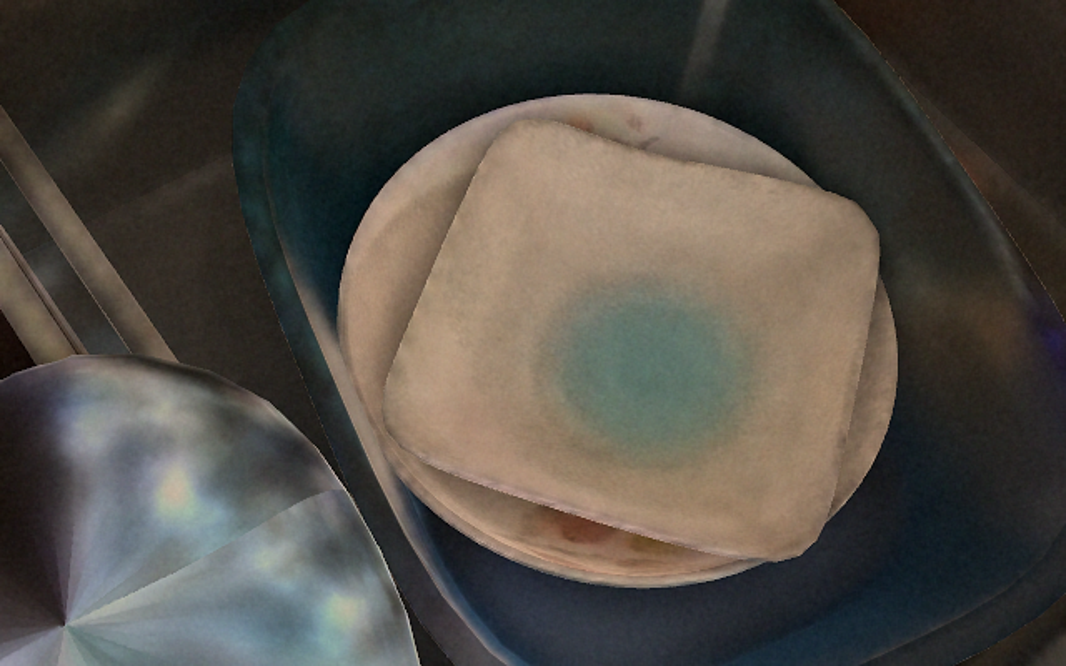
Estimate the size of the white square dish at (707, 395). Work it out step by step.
Actual size ≈ 16.4 cm
Edge pixels: (425, 284), (856, 394)
Size in the image = sqrt((856 - 425)^2 + (394 - 284)^2) = 445 px
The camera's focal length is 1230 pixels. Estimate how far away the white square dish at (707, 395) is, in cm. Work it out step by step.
Depth = focal length * actual size / size in the image = 1230 * 16.4 / 445 = 45.3 cm
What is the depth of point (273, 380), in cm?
48.2
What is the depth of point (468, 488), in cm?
44.4
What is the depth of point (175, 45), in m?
0.47
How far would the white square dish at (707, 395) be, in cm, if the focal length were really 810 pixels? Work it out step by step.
Depth = focal length * actual size / size in the image = 810 * 16.4 / 445 = 29.9 cm
